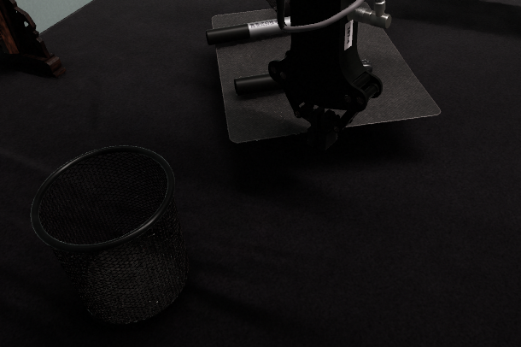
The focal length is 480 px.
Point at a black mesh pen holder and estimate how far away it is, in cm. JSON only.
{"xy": [116, 278], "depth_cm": 36.7}
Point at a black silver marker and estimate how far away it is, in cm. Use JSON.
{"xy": [246, 84], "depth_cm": 45.1}
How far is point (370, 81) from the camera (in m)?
0.362
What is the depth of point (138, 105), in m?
0.544
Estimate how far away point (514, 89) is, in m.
0.553
